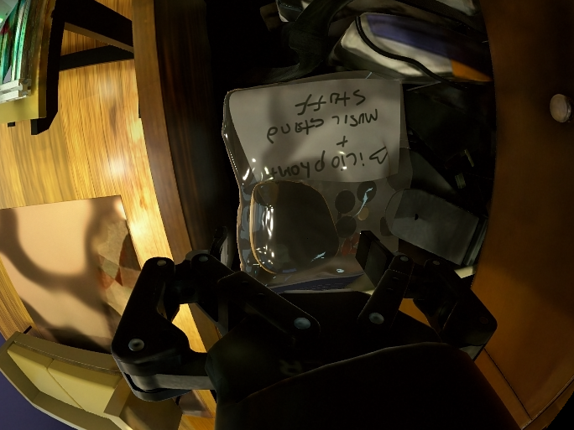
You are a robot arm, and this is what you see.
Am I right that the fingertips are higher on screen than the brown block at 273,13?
No.

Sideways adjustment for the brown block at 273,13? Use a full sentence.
The lateral move that lines the hand up with the brown block at 273,13 is 8mm left.

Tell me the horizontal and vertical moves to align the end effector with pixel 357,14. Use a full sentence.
The horizontal and vertical correction to target pixel 357,14 is 48mm right and 158mm up.

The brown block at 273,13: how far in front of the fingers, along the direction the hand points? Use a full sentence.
Moving straight along its axis, the tool tip reaches the level of the brown block at 273,13 after 83mm.

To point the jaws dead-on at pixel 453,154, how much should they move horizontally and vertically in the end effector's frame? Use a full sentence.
The sideways and vertical offset from the gripper's axis to pixel 453,154 is 139mm right and 57mm up.

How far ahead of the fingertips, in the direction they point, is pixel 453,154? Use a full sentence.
The gripper's remaining advance to be level with pixel 453,154 is 12mm.

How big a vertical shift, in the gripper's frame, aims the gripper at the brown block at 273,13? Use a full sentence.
In the gripper frame, the vertical correction needed to align with the brown block at 273,13 is 179mm up.

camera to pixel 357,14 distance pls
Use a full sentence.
Pixel 357,14 appears at a camera distance of 148mm.

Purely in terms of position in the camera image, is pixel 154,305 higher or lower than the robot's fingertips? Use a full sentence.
In the camera image, pixel 154,305 appears lower than the robot's fingertips.

